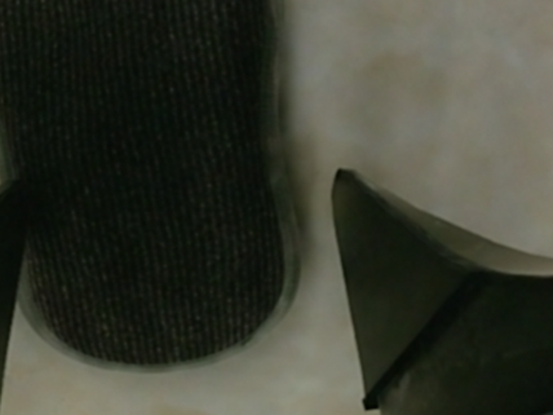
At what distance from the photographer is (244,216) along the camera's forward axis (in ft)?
0.514

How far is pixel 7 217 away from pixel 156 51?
0.058m

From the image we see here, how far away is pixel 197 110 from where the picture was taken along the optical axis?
0.143m

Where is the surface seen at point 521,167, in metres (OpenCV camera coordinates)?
(0.092, -0.013, 0.194)

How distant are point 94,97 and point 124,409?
0.398 feet

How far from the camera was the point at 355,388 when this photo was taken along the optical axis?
0.696 feet

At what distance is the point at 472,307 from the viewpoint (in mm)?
87

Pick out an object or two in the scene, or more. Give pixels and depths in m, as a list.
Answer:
- dish sponge (105, 137): 0.141 m

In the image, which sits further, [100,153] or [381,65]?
[381,65]

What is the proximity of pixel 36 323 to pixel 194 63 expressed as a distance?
0.099 metres

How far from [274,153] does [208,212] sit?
0.027 m

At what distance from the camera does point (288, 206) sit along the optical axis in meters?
0.169

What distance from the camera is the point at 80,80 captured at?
0.135 metres

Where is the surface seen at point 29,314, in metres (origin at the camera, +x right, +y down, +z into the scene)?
(-0.079, 0.037, 0.165)

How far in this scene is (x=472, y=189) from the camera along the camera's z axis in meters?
0.192

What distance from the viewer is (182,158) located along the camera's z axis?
0.147 metres
